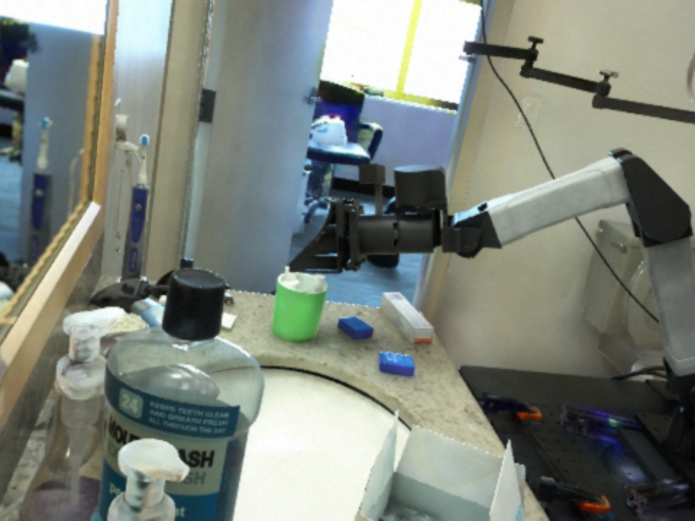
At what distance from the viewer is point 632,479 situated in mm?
993

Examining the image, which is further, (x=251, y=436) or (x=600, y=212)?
(x=600, y=212)

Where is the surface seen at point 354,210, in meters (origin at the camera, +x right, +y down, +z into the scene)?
(0.009, -0.068, 0.981)

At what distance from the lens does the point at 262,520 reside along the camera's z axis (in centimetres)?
89.5

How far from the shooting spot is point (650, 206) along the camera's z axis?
898 millimetres

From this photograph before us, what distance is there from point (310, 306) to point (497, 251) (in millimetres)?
1742

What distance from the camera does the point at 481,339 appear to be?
2.798 m

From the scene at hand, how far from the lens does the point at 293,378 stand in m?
1.047

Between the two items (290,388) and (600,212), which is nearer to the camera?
(290,388)

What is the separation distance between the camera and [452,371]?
1084 millimetres

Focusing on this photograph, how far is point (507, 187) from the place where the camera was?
2593 millimetres

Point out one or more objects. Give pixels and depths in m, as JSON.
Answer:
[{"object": "electric toothbrush", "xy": [136, 251], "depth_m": 1.091}, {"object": "white denture cleanser box", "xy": [472, 478], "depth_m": 0.520}, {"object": "green mug", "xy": [293, 326], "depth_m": 1.059}, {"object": "toothpaste carton", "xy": [396, 310], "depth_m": 1.209}]

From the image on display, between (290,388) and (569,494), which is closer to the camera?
(569,494)

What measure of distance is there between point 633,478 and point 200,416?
0.727 m

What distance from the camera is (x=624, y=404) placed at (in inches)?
49.33

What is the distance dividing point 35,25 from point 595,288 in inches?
95.74

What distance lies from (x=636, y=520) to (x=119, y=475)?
2.194 feet

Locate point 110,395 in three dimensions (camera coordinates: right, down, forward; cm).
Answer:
(-17.5, 10.0, 54.1)
